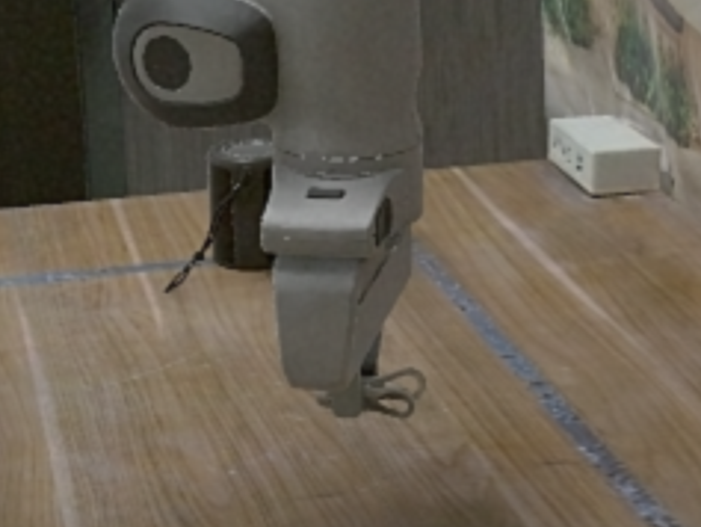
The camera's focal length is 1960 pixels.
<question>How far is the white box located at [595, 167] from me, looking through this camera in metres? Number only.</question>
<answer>1.88</answer>
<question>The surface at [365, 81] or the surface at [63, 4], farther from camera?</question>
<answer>surface at [63, 4]</answer>
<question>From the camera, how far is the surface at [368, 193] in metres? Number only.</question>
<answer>1.10</answer>
